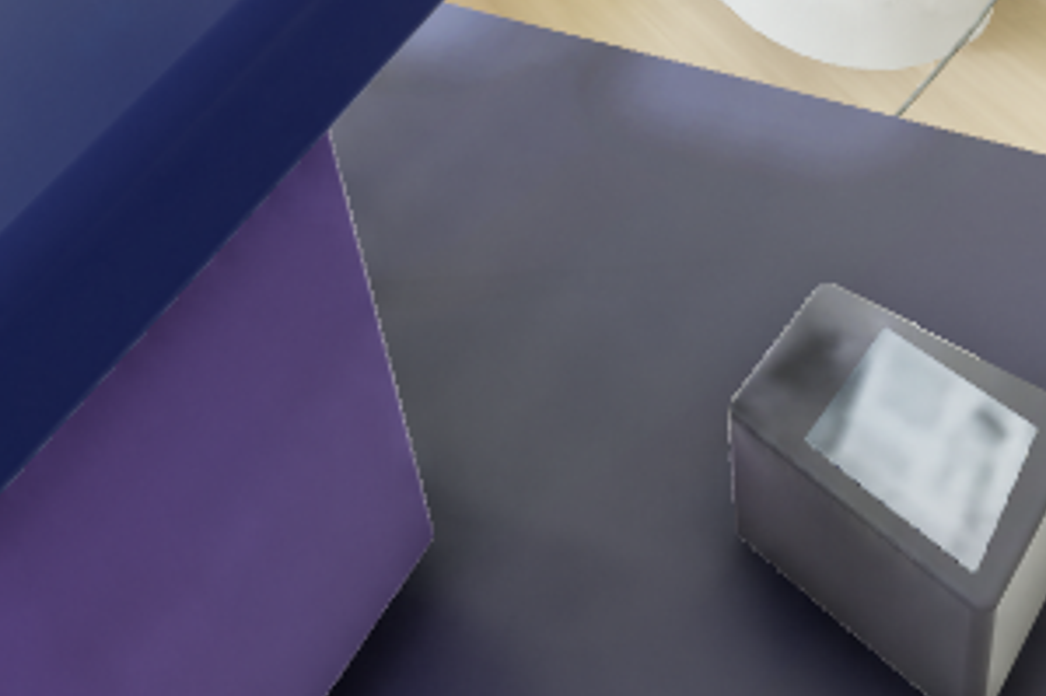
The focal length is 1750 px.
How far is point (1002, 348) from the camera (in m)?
0.371
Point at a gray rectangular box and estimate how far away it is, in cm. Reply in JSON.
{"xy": [911, 428], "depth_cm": 30.8}
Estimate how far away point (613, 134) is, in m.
0.428
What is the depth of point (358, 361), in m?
0.287
